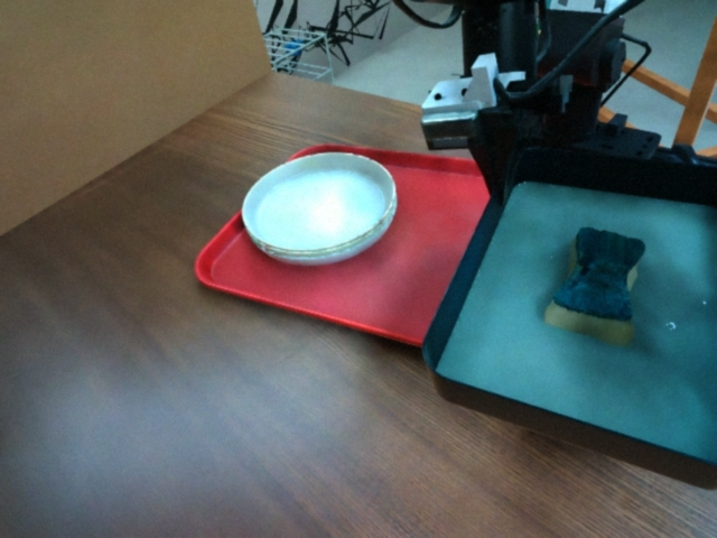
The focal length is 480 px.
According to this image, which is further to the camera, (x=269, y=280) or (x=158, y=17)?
(x=158, y=17)

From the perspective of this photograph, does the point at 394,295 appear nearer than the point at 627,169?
No

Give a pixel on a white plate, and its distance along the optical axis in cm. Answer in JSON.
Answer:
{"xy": [359, 198], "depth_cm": 58.9}

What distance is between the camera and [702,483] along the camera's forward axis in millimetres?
250

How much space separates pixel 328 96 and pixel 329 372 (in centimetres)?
59.1

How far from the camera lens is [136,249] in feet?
2.017

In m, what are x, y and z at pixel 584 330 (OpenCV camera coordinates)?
(0.154, 0.042, 0.328)

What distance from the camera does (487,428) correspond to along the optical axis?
37.7 cm

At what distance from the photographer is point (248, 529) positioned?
13.69 inches

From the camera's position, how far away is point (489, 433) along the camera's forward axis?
0.374 metres

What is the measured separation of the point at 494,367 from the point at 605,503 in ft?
0.401

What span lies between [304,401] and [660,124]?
7.040ft

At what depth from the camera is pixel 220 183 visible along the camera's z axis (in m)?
0.703

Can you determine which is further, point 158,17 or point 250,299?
point 158,17

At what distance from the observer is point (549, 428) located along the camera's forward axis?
0.276m

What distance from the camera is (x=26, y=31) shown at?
64.2cm

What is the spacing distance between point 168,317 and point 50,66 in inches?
17.26

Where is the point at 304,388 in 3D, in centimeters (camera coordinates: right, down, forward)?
(-4.8, 10.6, 42.8)
